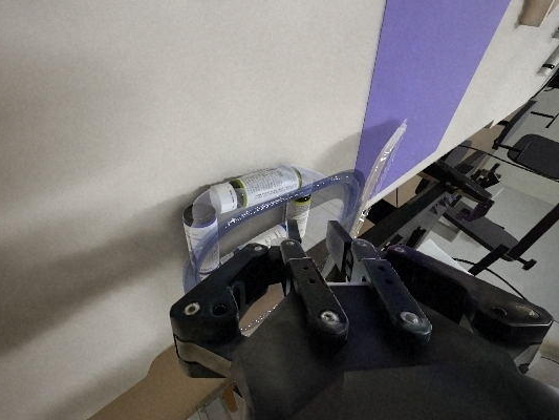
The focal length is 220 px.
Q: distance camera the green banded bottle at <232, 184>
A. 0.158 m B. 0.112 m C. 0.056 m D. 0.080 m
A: A
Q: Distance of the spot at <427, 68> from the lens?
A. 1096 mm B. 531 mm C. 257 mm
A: C
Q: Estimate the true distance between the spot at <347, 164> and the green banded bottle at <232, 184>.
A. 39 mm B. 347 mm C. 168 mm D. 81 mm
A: C
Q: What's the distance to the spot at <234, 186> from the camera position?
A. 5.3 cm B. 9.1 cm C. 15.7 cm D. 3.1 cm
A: C
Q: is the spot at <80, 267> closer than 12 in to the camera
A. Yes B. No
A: A
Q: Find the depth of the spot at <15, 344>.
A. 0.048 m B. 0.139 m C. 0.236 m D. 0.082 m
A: B
